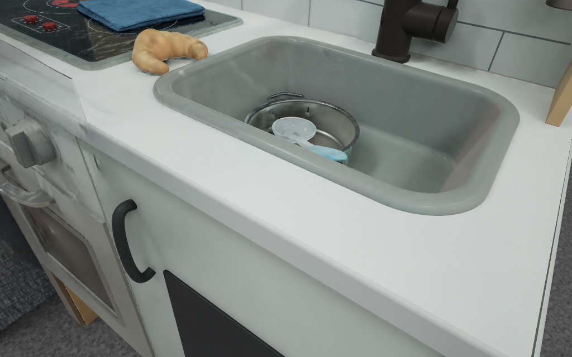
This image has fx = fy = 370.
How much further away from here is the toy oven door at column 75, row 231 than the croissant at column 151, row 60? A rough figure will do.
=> Roughly 11 centimetres farther from the camera.
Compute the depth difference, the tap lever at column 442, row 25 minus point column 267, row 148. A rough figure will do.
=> 8 centimetres, approximately.
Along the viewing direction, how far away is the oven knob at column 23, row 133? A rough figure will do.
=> The depth is 31 centimetres.
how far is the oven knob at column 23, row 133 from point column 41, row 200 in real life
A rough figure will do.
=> Around 11 centimetres.
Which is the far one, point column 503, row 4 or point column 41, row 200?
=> Point column 41, row 200 is further away.
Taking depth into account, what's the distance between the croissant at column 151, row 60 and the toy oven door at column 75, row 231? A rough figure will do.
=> Somewhere around 23 centimetres.
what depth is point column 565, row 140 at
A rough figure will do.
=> Looks like 25 centimetres.
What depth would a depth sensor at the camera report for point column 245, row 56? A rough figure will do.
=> That's 35 centimetres.
